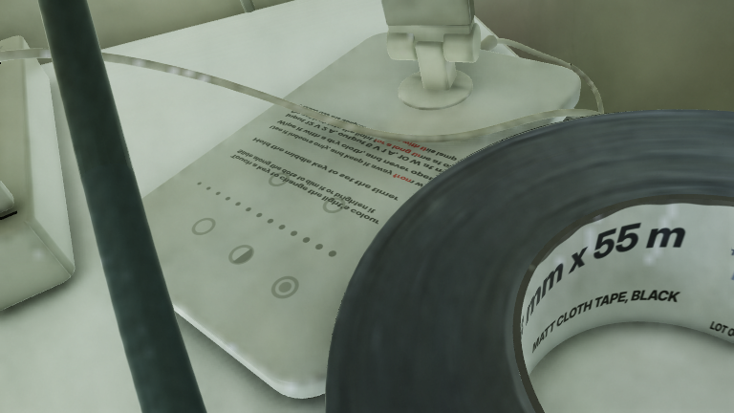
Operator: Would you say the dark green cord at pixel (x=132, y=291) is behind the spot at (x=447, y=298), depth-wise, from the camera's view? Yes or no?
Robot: No.
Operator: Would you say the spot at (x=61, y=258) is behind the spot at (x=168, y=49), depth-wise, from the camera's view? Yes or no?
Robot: No.
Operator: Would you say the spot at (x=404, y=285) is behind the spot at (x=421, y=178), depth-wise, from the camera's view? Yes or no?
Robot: No.
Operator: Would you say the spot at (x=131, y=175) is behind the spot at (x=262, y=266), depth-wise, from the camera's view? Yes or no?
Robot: No.
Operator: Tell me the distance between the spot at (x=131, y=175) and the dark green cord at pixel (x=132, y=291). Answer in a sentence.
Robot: The distance from the spot at (x=131, y=175) to the dark green cord at pixel (x=132, y=291) is 0.9 inches.
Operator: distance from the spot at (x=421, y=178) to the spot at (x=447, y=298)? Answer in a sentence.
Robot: In the real scene, the spot at (x=421, y=178) and the spot at (x=447, y=298) are separated by 3.6 inches, point to point.
